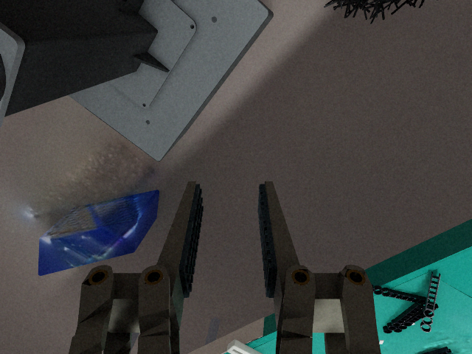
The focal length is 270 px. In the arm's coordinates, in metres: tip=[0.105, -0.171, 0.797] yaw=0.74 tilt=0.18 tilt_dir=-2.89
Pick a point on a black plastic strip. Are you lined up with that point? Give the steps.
Black plastic strip: pixel (438, 278)
Spot straight below the gripper: (277, 49)
Error right in the image ≈ 0.198 m
Error up in the image ≈ -0.145 m
Image right, in the arm's axes = (cos(yaw), sin(yaw)) = (cos(0.74), sin(0.74)) = (0.738, 0.674)
Image up, in the arm's axes = (-sin(yaw), cos(yaw)) = (-0.674, 0.738)
Move = error right × image right + error up × image up = 0.198 × (0.738, 0.674) + (-0.145) × (-0.674, 0.738) = (0.244, 0.026) m
Target = tip + move = (0.105, -0.171) + (0.244, 0.026) = (0.349, -0.145) m
Distance to move = √(0.244² + 0.026²) = 0.245 m
Lined up (within 0.02 m)? 0.245 ≥ 0.02, so no
